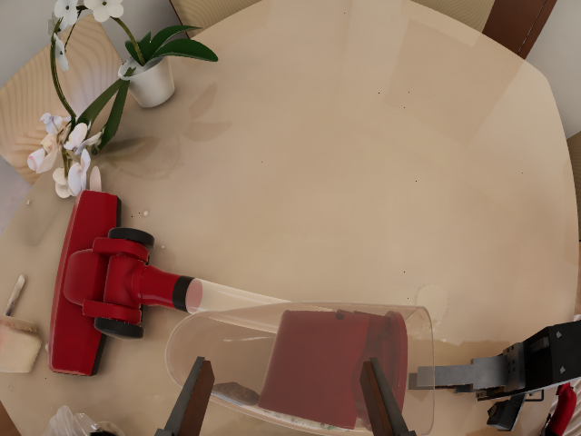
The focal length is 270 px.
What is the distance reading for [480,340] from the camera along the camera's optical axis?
242 mm

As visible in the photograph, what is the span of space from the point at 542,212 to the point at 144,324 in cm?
61.3

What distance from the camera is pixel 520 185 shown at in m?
0.333

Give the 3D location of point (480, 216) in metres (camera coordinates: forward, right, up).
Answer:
(0.310, 0.267, 0.002)

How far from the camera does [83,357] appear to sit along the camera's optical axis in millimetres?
203

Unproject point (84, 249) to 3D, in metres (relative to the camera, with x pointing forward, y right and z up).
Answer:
(0.254, -0.247, -0.038)

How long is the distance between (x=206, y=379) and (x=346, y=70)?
0.499 m

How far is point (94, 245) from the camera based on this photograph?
235 millimetres

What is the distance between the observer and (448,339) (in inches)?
9.68

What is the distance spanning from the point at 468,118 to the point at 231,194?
0.436 metres

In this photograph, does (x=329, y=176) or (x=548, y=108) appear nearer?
(x=329, y=176)

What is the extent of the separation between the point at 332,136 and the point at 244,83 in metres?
0.190

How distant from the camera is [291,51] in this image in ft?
1.516

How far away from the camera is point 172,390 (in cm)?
22.6

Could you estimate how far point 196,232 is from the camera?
30.2cm

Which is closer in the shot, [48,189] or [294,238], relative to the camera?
[294,238]

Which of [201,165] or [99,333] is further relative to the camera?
[201,165]

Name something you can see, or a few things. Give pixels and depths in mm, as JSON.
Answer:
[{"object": "potted white orchid", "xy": [155, 88], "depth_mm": 365}]
